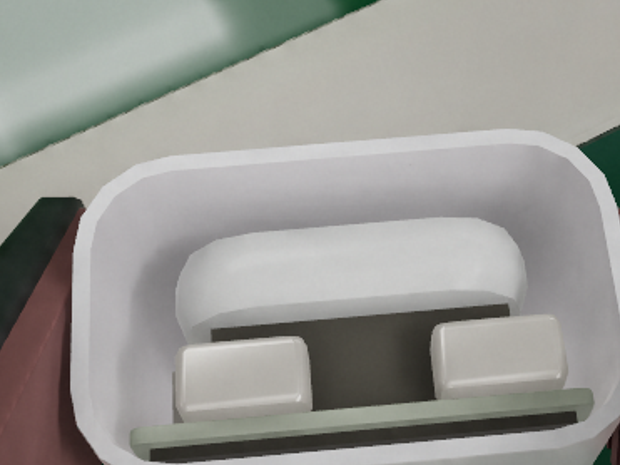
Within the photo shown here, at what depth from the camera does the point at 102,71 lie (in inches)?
8.57

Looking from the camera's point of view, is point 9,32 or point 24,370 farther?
point 9,32

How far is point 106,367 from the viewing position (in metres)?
0.10

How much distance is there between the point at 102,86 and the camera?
21.6 centimetres

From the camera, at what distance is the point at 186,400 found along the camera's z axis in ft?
0.32

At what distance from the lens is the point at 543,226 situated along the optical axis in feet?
0.37

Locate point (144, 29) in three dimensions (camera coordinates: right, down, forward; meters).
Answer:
(-0.029, -0.036, 0.221)

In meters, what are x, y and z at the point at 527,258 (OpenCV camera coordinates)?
(0.021, 0.003, 0.121)

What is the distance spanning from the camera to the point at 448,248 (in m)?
0.10

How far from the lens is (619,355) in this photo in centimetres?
9.6

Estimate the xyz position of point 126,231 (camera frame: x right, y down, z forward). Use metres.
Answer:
(-0.016, 0.000, 0.107)

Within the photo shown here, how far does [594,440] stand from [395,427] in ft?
0.05

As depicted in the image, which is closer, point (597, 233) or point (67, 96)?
point (597, 233)

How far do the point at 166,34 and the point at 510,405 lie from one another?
0.452 feet

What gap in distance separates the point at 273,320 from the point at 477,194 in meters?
0.02

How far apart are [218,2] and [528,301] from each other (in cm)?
11.2

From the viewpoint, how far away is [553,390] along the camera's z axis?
3.87 inches

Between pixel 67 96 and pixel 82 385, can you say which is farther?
pixel 67 96

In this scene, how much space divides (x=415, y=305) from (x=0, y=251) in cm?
3.5

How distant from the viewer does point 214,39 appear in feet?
0.72

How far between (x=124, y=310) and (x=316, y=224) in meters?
0.02
